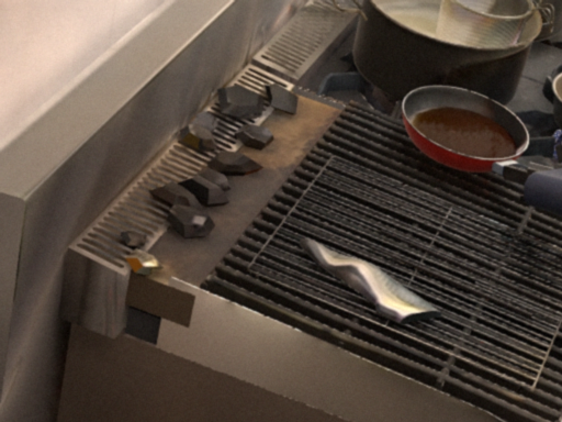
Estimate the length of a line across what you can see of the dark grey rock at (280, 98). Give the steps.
Actual size ≈ 5.3 cm
Opposite edges: (265, 90), (296, 107)
Size in the image = sqrt((296 - 265)^2 + (107 - 90)^2) = 35 px
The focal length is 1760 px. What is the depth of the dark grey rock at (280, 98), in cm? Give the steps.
Depth = focal length * actual size / size in the image = 1760 * 5.3 / 35 = 266.5 cm
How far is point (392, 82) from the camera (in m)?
2.626
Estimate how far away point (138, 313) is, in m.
2.174
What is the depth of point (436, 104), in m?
2.531
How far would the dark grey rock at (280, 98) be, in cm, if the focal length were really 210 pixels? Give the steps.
Depth = focal length * actual size / size in the image = 210 * 5.3 / 35 = 31.8 cm
